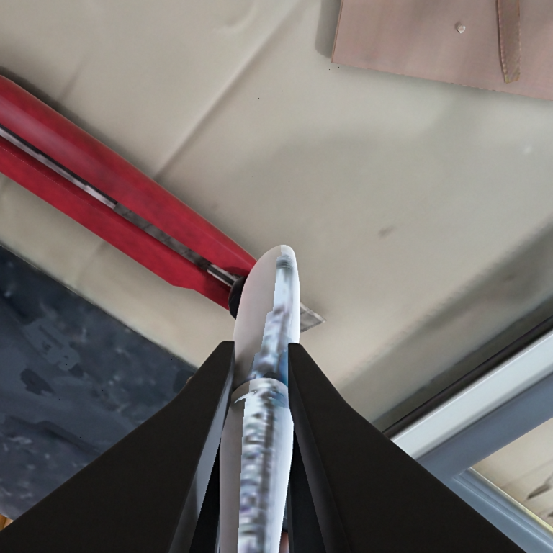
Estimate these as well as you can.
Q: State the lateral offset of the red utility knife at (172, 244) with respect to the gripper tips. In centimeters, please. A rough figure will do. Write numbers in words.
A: left: four centimetres
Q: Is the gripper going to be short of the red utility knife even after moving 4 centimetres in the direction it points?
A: yes
